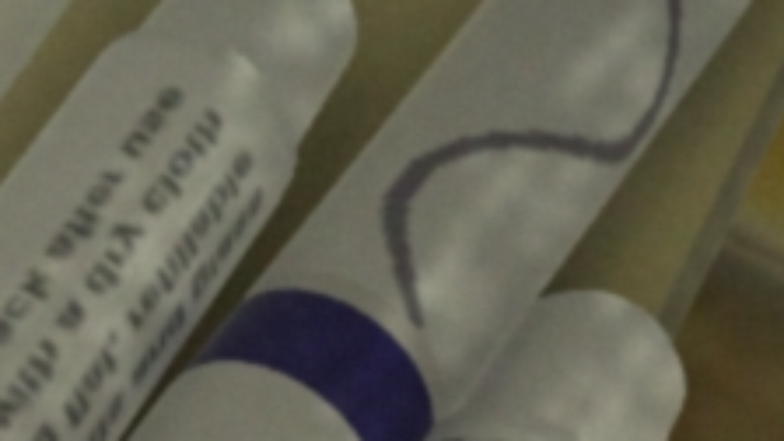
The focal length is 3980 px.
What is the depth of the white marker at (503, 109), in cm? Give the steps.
Physical size: about 1.7 cm
Opposite edges: (438, 58), (612, 193)
Apparent size = sqrt((612 - 438)^2 + (193 - 58)^2) = 220 px
Depth = focal length * physical size / apparent size = 3980 * 1.7 / 220 = 30.8 cm
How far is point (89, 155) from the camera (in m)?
0.292
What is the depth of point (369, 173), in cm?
30.3
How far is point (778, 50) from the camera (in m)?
0.351
